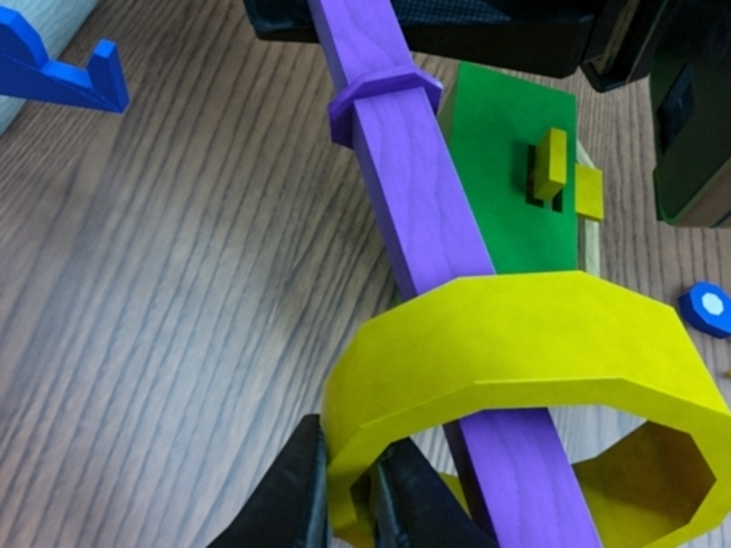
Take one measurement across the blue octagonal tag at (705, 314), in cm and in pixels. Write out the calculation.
True size ≈ 2.7 cm
Endpoints: (692, 327), (726, 295)
Size in pixels = sqrt((726 - 692)^2 + (327 - 295)^2) = 47 px
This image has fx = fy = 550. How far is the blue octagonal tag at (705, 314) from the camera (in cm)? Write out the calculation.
Distance = focal length * true size / size in pixels = 550 * 2.7 / 47 = 31.6 cm
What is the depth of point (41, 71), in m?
0.17
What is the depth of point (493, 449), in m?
0.08
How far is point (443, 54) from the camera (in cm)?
13.8
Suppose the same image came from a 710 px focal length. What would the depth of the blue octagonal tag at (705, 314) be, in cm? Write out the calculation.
Distance = focal length * true size / size in pixels = 710 * 2.7 / 47 = 40.8 cm
